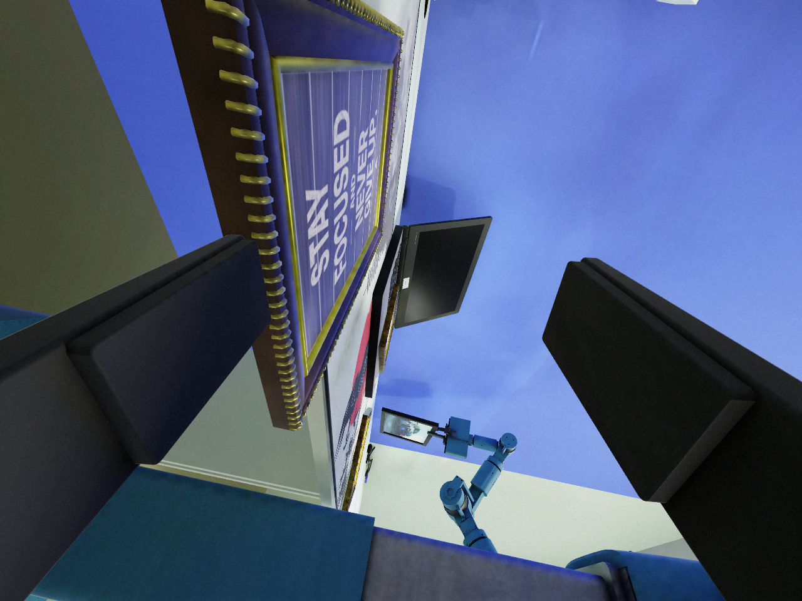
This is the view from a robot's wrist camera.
<question>So is the spot at pixel (x=334, y=115) left of the fingers, or right of them?</question>
<answer>left</answer>
<question>Distance, please: fingertips to the spot at pixel (x=364, y=27). In centimetres, please. No need to be exact.</question>
<answer>15 cm</answer>
<question>In tool terms, how much left/right and up/down until the tool tip points at the spot at pixel (x=232, y=44) (centimetres)? No need to be exact.</question>
<answer>4 cm left; 5 cm up</answer>
